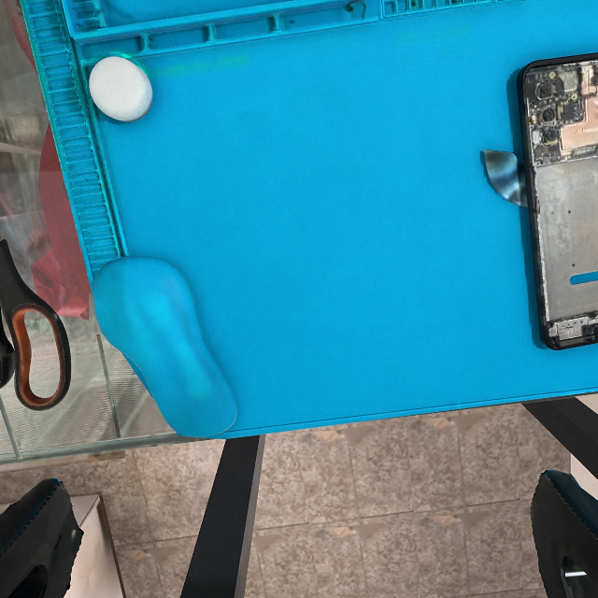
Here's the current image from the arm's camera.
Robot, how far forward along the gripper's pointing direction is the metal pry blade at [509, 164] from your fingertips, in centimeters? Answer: 22.3
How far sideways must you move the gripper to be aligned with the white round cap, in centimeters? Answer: left by 9.3
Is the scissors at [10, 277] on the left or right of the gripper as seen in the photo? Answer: left
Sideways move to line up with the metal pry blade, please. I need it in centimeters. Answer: right by 12.3
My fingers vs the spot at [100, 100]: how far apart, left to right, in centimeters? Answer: left by 10.9
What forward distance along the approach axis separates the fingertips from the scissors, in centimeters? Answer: 19.9
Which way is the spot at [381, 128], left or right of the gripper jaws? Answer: right
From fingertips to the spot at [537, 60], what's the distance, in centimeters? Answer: 27.1
